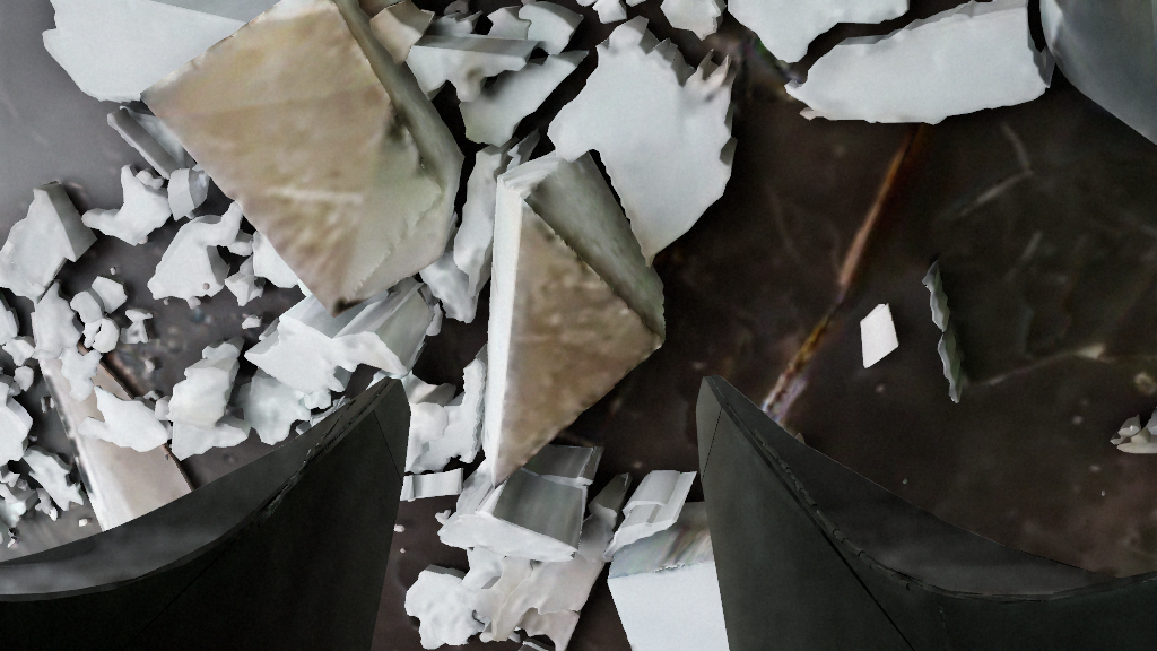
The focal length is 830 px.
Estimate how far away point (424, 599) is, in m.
0.238
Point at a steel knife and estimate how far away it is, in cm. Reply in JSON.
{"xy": [109, 468], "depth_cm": 23.0}
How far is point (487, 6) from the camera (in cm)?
19.4
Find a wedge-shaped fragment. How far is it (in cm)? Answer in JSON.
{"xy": [563, 349], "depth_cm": 18.4}
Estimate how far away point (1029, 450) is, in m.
0.224
